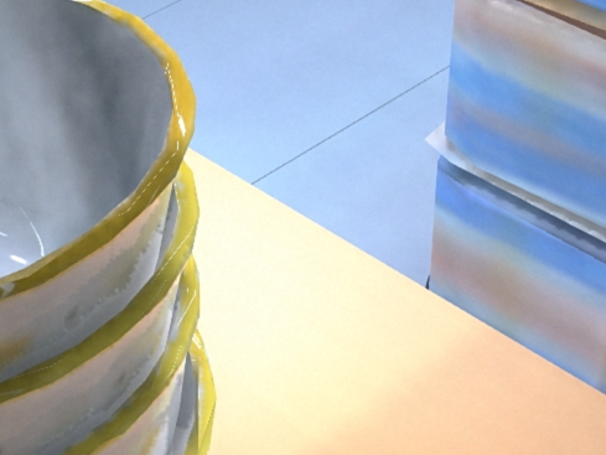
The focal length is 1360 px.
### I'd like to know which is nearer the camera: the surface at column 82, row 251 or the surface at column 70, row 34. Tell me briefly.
Should be the surface at column 82, row 251.

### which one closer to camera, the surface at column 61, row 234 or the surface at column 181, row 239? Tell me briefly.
the surface at column 181, row 239

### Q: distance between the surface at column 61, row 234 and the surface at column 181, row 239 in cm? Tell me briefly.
Close to 5.4 centimeters.

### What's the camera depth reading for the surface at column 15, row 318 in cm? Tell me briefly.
Estimated at 19.6 centimeters.

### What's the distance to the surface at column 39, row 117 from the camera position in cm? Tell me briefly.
Estimated at 27.8 centimeters.

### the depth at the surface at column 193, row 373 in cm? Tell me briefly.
Around 27.3 centimeters.

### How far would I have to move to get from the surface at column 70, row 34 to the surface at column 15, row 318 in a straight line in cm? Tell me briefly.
I'd say 8.8 centimeters.

